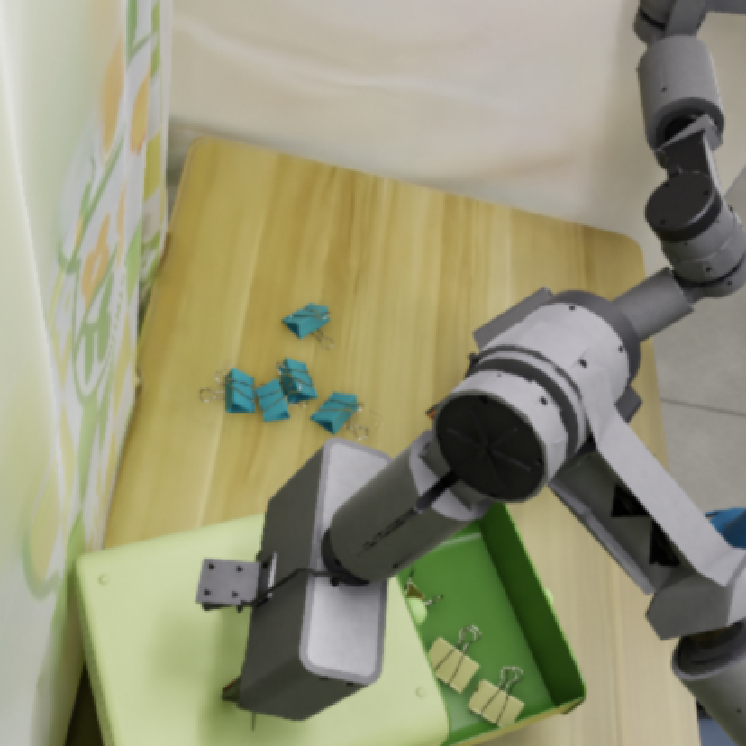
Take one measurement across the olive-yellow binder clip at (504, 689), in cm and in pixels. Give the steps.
Physical size ≈ 5.5 cm
Edge pixels: (486, 720), (517, 667)
Size in the image = √((517 − 486)² + (720 − 667)²) = 61 px
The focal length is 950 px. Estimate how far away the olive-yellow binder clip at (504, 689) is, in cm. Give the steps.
Depth = focal length × physical size / size in the image = 950 × 5.5 / 61 = 85.7 cm
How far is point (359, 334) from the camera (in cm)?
107.3
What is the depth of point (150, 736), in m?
0.584
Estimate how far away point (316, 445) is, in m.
0.981
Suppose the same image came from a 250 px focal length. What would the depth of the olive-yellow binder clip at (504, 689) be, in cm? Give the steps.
Depth = focal length × physical size / size in the image = 250 × 5.5 / 61 = 22.5 cm
